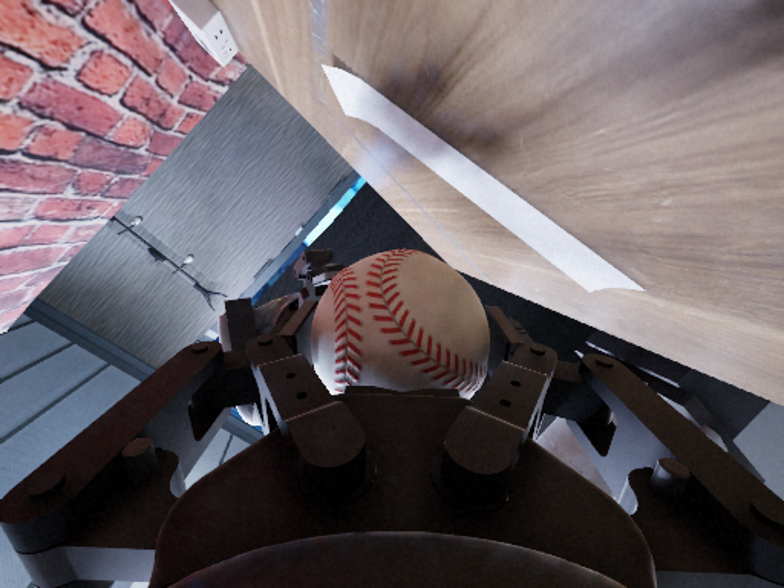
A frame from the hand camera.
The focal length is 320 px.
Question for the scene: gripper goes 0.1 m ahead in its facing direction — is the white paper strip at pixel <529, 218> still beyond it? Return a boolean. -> True
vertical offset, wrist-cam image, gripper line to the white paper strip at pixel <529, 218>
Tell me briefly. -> Just 0.027 m up.
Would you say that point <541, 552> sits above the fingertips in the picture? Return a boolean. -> False.
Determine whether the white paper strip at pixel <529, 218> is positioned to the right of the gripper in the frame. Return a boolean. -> True
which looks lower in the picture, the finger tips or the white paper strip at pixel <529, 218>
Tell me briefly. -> The finger tips are lower in the picture.
